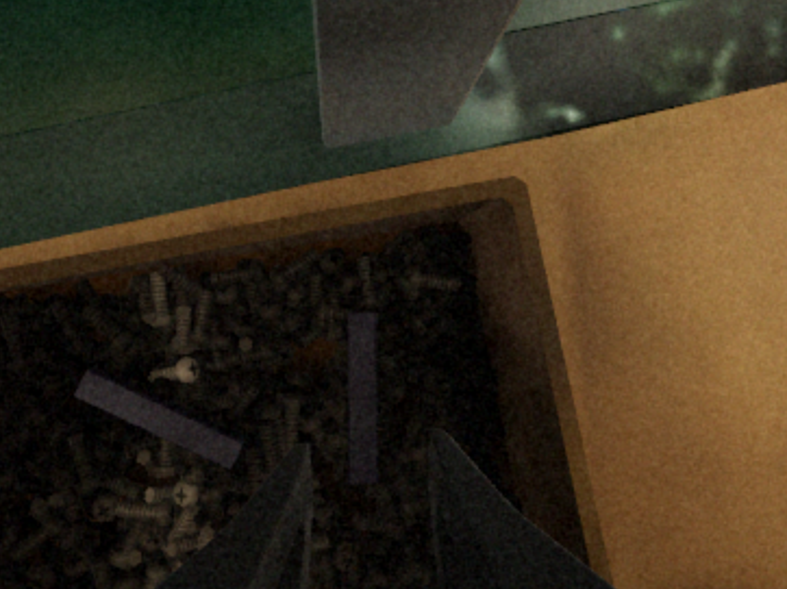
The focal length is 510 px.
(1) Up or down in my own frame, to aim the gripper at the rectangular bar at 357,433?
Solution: down
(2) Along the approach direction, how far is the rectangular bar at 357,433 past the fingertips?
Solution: 3.7 centimetres
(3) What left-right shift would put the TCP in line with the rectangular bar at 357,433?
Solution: 0.3 centimetres left
